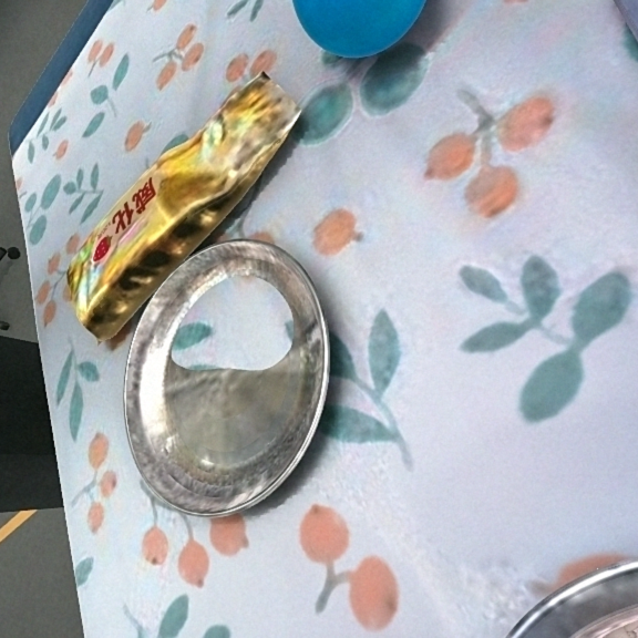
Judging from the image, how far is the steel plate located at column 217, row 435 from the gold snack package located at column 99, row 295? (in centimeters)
Estimated: 11.5 cm.
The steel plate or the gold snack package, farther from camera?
the gold snack package
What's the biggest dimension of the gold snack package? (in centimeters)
Looks like 17.9 cm.
